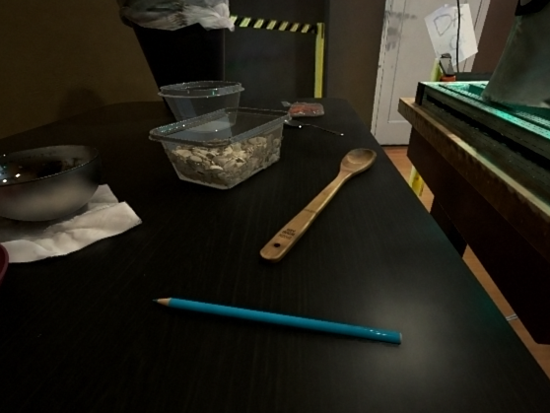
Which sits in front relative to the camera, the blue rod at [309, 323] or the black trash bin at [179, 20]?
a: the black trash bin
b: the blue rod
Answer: b
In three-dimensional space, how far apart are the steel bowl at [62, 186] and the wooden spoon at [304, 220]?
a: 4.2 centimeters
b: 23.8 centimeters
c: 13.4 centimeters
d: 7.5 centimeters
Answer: b
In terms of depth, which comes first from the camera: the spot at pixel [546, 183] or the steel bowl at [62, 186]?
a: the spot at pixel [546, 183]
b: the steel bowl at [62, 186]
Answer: a
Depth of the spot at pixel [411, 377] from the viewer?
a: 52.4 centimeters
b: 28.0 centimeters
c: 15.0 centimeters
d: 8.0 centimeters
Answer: c
